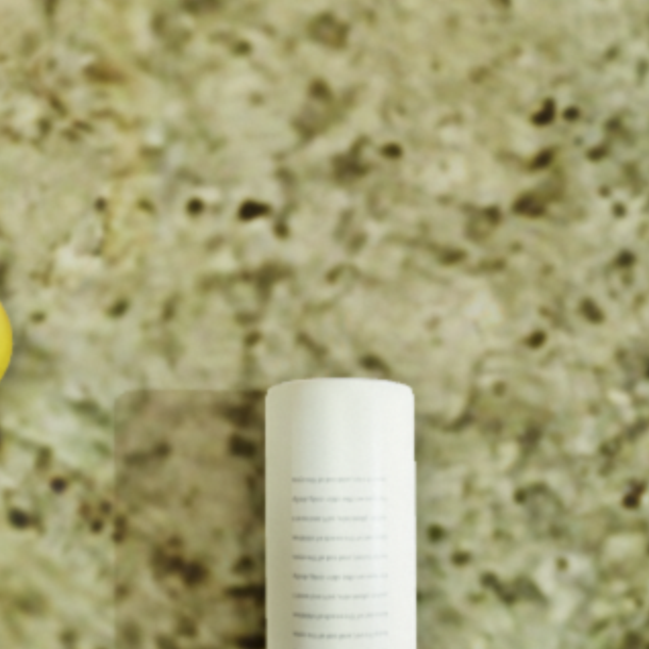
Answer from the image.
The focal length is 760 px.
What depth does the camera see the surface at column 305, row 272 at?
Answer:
approx. 20.4 centimetres
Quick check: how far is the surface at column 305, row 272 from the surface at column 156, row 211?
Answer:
approx. 4.2 centimetres
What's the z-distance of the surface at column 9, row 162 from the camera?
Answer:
approx. 21.3 centimetres
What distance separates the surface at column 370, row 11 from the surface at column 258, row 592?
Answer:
approx. 15.5 centimetres
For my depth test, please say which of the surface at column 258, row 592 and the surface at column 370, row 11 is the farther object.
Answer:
the surface at column 370, row 11
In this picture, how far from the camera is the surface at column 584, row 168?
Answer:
approx. 20.7 centimetres
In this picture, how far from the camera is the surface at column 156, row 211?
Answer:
approx. 20.9 centimetres
